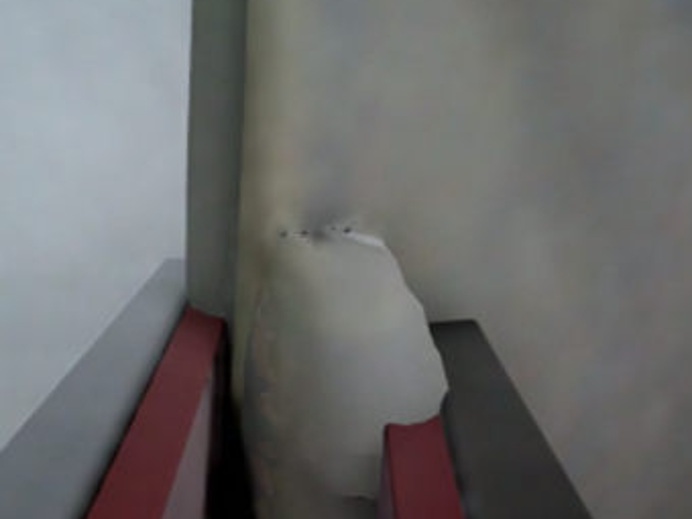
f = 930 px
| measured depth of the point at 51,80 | 251 millimeters |
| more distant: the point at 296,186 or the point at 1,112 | the point at 1,112 |
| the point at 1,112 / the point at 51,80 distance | 17 millimeters |
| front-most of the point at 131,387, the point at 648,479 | the point at 131,387 |
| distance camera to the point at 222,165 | 60 millimeters |
